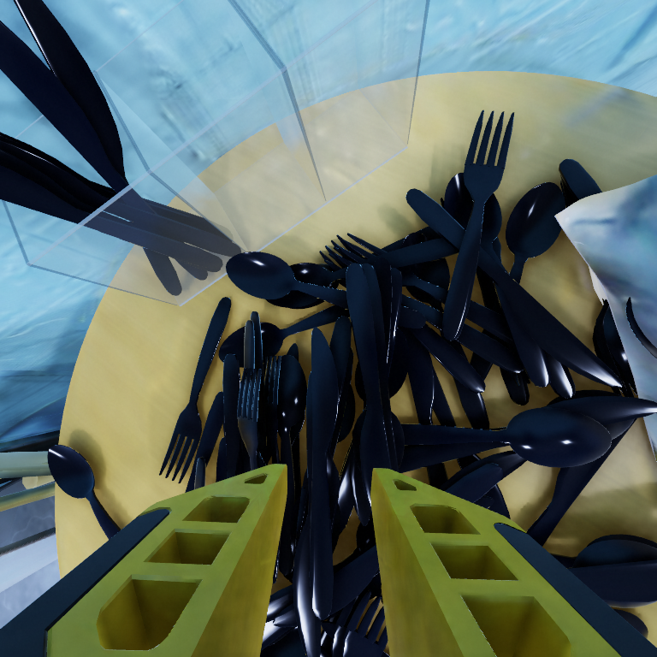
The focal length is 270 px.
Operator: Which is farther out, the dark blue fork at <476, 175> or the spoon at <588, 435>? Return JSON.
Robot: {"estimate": "dark blue fork"}
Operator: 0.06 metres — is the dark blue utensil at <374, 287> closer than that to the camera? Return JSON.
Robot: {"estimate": false}
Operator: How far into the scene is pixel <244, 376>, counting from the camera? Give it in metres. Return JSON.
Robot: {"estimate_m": 0.182}
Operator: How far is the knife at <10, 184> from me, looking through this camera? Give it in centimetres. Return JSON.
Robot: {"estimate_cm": 12.9}
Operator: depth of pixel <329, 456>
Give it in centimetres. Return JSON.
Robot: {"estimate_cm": 16.5}
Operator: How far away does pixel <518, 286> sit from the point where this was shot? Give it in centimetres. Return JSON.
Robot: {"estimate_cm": 15.7}
